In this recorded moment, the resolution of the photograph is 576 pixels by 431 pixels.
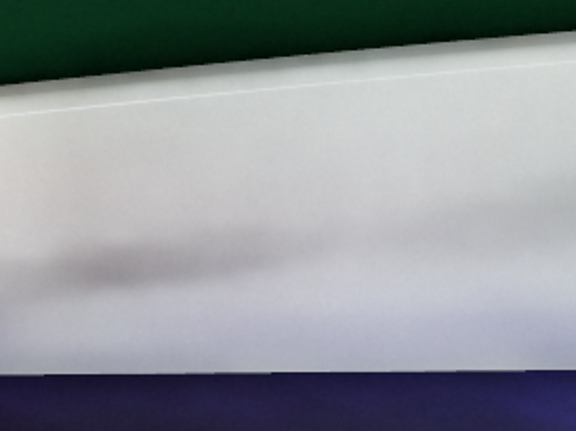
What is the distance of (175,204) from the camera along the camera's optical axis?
131mm

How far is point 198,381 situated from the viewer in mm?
142

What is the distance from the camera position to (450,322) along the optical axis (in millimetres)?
139

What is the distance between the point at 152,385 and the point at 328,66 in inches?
1.42

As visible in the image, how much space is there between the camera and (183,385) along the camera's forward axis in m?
0.142

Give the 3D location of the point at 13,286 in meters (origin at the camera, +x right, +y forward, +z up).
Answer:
(-0.024, 0.136, -0.006)

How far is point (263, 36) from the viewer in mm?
125

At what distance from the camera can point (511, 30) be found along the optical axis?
0.125m

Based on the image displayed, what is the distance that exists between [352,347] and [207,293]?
14 millimetres

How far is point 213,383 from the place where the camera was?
0.465ft

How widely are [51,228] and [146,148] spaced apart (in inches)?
0.47

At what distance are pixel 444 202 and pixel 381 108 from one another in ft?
0.037

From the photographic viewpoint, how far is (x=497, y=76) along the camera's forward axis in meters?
0.123

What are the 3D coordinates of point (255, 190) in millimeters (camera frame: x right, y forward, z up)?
(-3, 130, 2)

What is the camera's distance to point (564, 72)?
122mm

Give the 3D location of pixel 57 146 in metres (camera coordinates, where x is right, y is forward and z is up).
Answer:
(-0.019, 0.127, 0.006)
